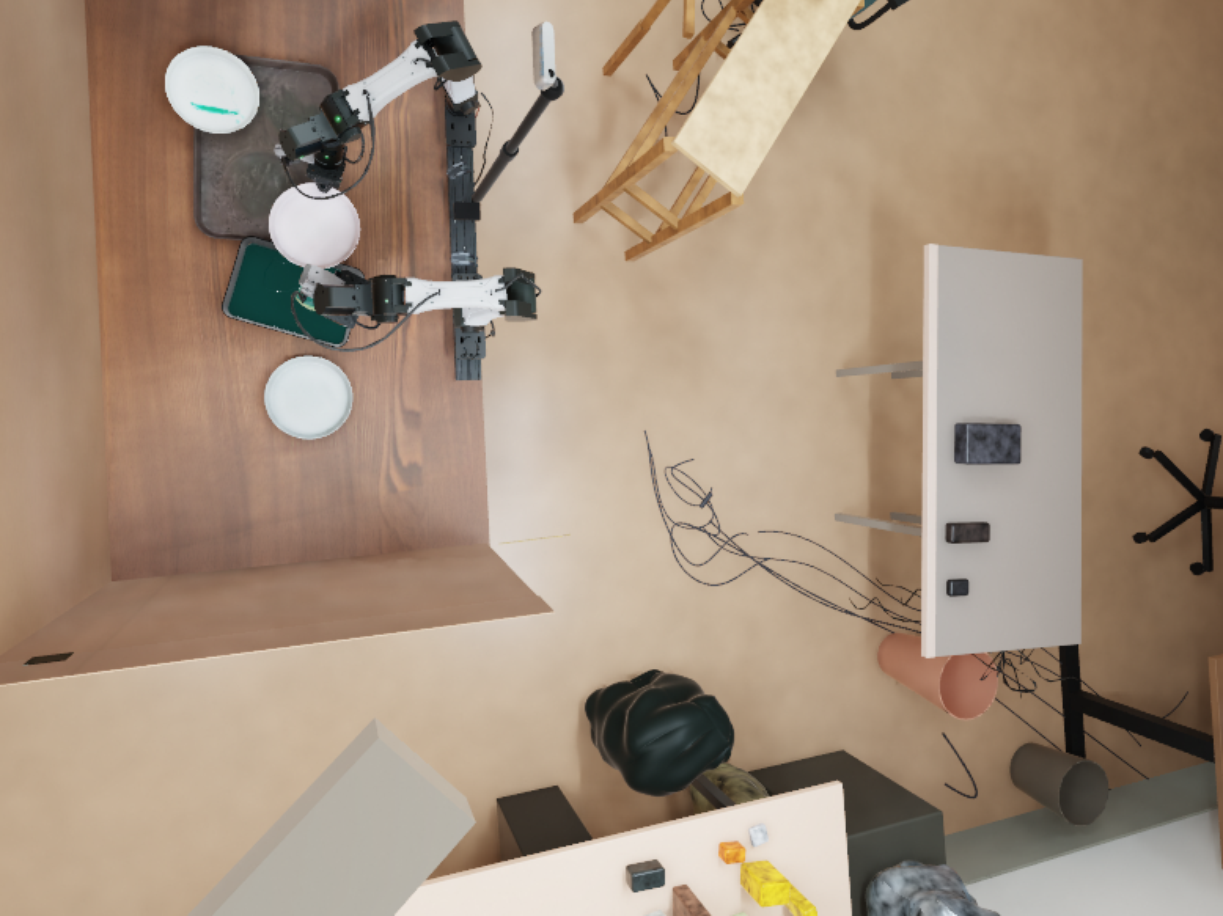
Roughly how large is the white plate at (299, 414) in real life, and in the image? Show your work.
Real size ≈ 18.2 cm
Edges: (308, 356), (308, 437)
Size in the image = 437 - 356 = 81 px
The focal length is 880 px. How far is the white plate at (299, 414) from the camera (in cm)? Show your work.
Distance from the camera = focal length · real size / size in the image = 880 · 18.2 / 81 = 197.7 cm
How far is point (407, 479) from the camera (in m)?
2.052
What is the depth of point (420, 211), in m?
2.069
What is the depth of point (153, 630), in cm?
136.4
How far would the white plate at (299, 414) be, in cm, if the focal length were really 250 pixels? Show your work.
Distance from the camera = focal length · real size / size in the image = 250 · 18.2 / 81 = 56.2 cm
